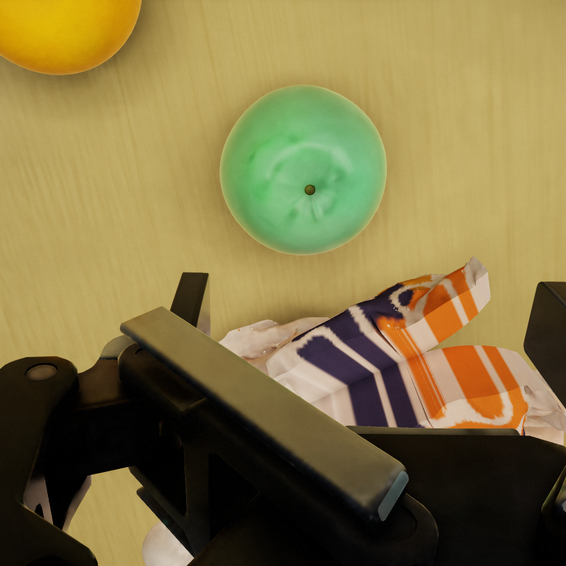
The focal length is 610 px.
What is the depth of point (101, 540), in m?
0.433
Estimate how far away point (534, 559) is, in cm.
7.7
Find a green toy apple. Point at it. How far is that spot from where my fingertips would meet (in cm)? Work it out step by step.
Where the fingertips would meet: at (363, 288), depth ≈ 17.4 cm
Green toy apple: at (306, 161), depth ≈ 25.2 cm
Forward = object depth − fingertip depth = 25.2 − 17.4 = 7.8 cm
Right of the fingertips ≈ -1.3 cm
Down from the fingertips ≈ -5.2 cm
Total distance = √(forward² + right² + down²) = √(7.8² + (-1.3)² + (-5.2)²) = 9.5 cm
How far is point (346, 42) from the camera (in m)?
0.302
